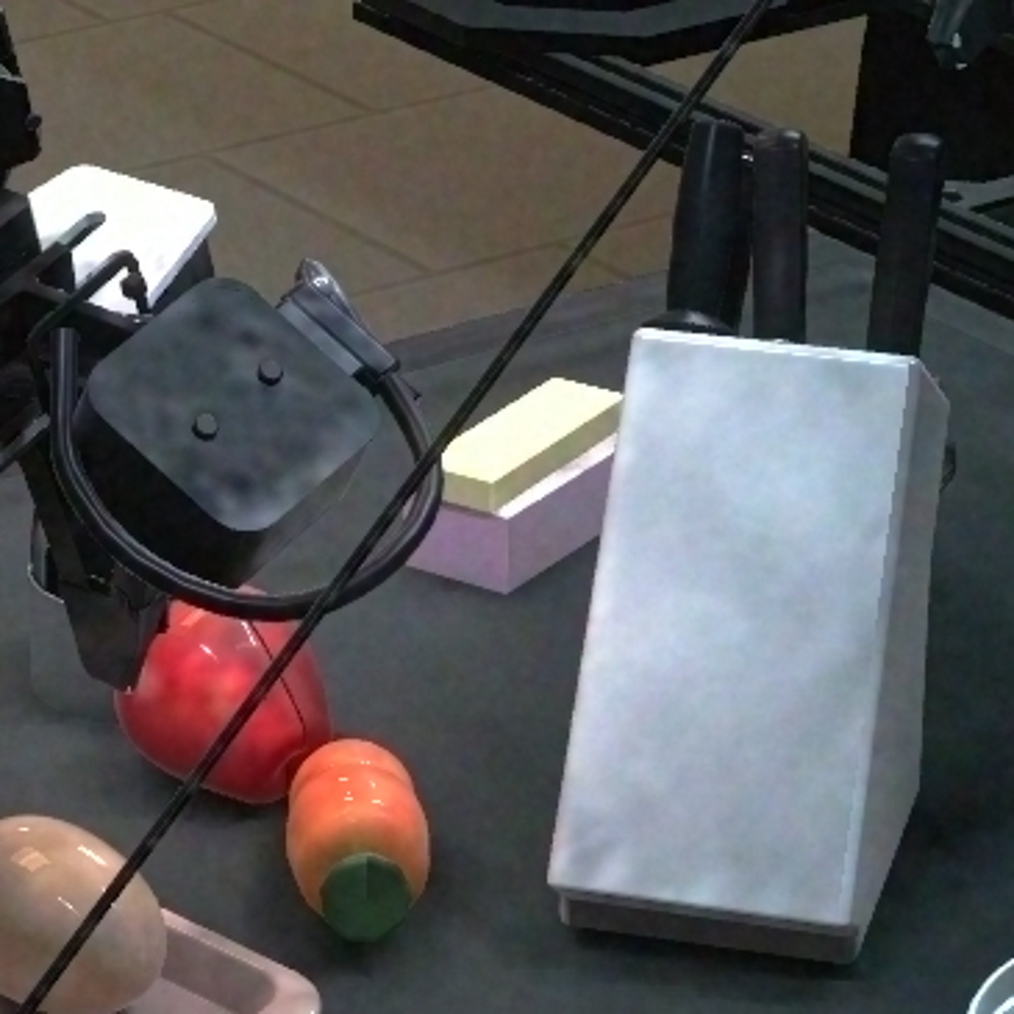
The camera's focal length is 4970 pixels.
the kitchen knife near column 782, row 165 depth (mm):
1204
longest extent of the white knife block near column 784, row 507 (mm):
146
